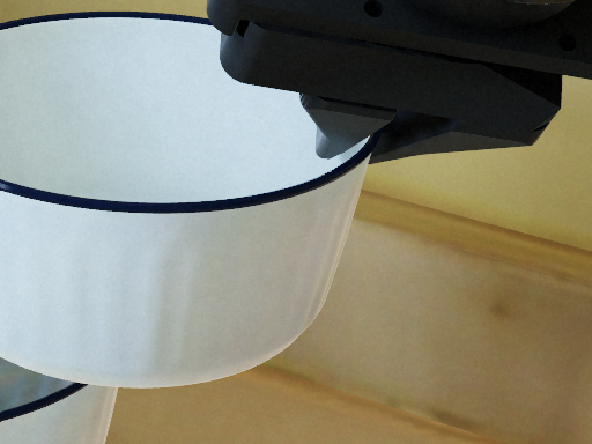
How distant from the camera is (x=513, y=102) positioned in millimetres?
469

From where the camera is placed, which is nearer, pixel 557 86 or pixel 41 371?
pixel 557 86

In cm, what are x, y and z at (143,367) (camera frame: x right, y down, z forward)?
(-3.4, 3.2, 50.4)

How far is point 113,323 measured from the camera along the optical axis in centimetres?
49.6

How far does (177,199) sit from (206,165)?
0.012 m

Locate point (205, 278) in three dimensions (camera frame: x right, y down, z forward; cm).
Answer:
(-2.0, 1.2, 49.3)

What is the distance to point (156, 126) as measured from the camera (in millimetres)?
585

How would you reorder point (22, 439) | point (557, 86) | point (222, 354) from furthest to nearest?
point (22, 439) > point (222, 354) > point (557, 86)

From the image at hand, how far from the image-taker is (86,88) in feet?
1.901

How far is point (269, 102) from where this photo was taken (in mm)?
573

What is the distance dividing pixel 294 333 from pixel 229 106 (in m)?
0.079

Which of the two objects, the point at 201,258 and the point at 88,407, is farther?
the point at 88,407

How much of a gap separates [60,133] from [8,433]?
0.078m

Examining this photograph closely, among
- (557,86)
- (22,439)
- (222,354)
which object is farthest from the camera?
(22,439)

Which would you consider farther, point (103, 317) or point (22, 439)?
point (22, 439)

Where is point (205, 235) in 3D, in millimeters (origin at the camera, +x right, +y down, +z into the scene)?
(-19, 3, 486)

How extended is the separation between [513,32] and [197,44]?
0.472 feet

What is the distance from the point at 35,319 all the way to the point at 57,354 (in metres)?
0.010

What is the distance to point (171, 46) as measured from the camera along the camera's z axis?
1.901ft

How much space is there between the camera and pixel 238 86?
577 millimetres

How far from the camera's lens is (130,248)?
48.4 cm

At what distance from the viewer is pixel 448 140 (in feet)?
1.611

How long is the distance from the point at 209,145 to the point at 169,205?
106 mm
